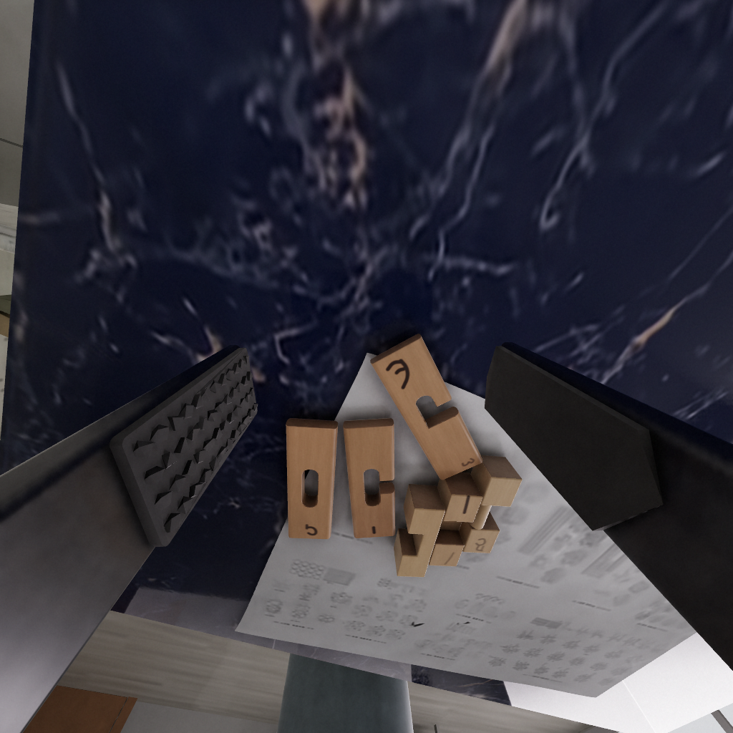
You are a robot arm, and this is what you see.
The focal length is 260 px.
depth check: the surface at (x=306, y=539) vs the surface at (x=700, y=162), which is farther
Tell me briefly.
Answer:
Looks like the surface at (x=306, y=539).
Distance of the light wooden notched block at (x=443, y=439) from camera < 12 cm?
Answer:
no
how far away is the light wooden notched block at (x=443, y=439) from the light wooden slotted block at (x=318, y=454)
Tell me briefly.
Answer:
7.3 cm or so.
